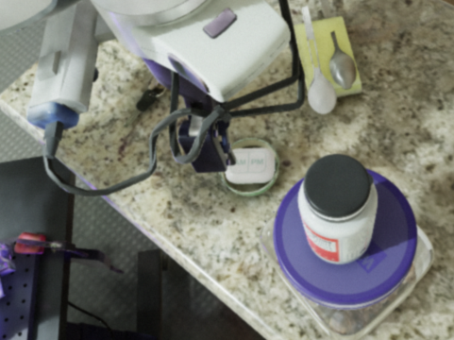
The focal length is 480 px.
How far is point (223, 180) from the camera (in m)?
0.572
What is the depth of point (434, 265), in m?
0.526
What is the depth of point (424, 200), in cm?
55.7
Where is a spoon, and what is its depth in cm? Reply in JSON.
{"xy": [320, 85], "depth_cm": 59.8}
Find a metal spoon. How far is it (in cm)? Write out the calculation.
Pixel: (344, 65)
Opposite edges: (329, 63), (351, 57)
Size in the image = sqrt((351 - 329)^2 + (63 - 57)^2) = 23 px
Actual size ≈ 2.9 cm
Depth = focal length * actual size / size in the image = 480 * 2.9 / 23 = 60.5 cm
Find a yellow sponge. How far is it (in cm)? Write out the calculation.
Pixel: (323, 30)
Opposite edges: (319, 62), (352, 52)
Size in the image = sqrt((352 - 319)^2 + (62 - 52)^2) = 34 px
Actual size ≈ 4.7 cm
Depth = focal length * actual size / size in the image = 480 * 4.7 / 34 = 66.4 cm
